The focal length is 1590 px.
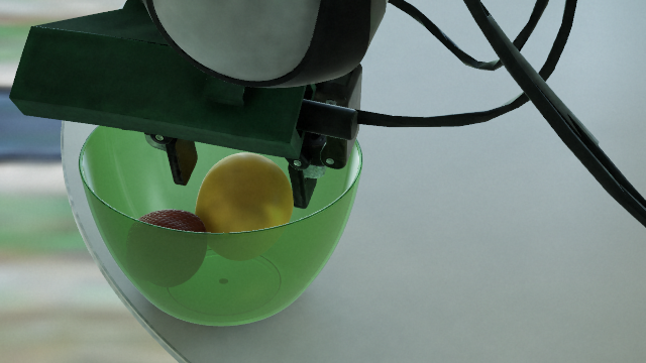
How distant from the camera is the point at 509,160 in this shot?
1019mm

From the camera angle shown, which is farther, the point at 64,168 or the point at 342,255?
the point at 64,168

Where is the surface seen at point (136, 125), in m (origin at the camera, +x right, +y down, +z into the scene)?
(-0.083, -0.025, 0.704)

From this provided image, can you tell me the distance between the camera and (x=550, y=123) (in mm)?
541

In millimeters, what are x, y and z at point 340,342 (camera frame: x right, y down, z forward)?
(10, 87, 856)

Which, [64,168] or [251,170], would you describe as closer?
[251,170]

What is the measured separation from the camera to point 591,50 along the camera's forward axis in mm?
1152

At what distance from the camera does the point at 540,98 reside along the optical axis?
0.542m

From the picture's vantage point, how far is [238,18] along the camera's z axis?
0.564 metres

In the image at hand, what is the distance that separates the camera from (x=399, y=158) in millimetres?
1019

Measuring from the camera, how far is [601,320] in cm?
87.7

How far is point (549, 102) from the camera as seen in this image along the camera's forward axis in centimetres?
54.3

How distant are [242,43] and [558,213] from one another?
43.7 cm

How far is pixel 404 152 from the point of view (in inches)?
40.37

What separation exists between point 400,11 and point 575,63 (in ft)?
0.477

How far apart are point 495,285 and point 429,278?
3.7 centimetres

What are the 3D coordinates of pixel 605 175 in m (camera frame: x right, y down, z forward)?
(0.095, -0.002, 0.537)

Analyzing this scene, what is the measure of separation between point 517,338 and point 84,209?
0.278 metres

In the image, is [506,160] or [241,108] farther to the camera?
[506,160]

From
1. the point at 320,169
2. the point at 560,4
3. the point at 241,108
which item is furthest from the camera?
the point at 560,4

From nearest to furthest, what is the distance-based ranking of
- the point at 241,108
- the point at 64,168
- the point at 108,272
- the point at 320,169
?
1. the point at 241,108
2. the point at 320,169
3. the point at 108,272
4. the point at 64,168

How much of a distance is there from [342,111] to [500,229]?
0.292 metres

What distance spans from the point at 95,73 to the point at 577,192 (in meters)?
0.390
